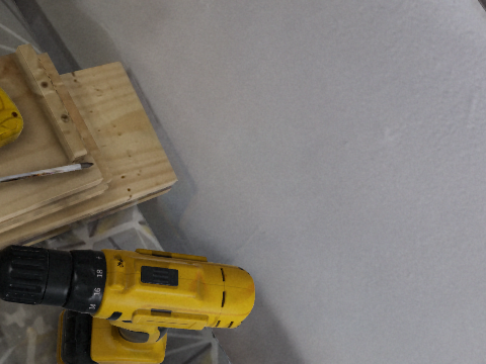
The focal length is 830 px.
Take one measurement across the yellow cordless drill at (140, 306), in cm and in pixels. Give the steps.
Actual size ≈ 16.8 cm
Opposite edges: (15, 302), (250, 310)
Size in the image = √((250 - 15)² + (310 - 302)²) = 235 px
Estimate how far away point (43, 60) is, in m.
0.783
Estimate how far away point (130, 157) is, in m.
0.817
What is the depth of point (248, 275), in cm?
62.7
